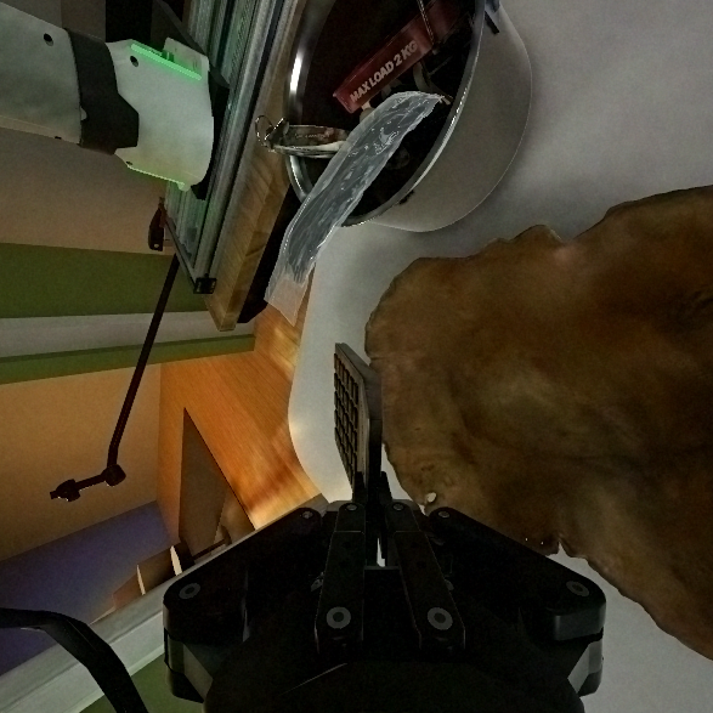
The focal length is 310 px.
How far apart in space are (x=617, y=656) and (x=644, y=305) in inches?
10.27

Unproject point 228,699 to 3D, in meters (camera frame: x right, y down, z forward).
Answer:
(-0.027, 0.072, 0.067)

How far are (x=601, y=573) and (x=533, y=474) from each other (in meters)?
0.064

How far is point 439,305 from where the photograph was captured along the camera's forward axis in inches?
10.51

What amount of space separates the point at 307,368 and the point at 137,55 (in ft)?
1.414

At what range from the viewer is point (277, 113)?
1.328ft

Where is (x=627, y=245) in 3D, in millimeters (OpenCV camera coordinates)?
(145, -60, 166)

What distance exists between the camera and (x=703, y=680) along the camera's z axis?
0.662 ft

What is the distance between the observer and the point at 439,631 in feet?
0.245

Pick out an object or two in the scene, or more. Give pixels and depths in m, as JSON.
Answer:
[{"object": "dark red container", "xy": [380, 69], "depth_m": 0.217}, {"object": "clear plastic strip", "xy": [409, 112], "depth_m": 0.217}]

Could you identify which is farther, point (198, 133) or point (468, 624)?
point (198, 133)

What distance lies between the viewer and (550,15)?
8.18 inches

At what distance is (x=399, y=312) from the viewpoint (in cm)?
28.6

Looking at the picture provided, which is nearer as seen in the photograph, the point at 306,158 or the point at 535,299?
the point at 535,299

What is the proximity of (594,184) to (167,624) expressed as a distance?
305mm

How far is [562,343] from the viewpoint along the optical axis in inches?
8.57

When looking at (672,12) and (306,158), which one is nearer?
(672,12)

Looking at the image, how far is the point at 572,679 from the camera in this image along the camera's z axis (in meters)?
0.079
